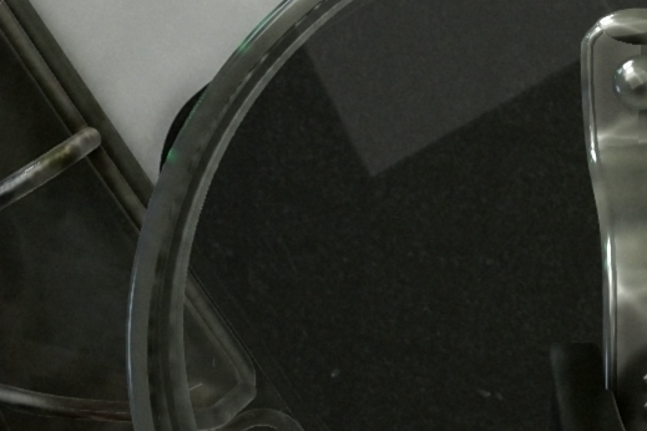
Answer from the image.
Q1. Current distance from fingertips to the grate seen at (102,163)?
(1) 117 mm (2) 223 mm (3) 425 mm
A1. (2)

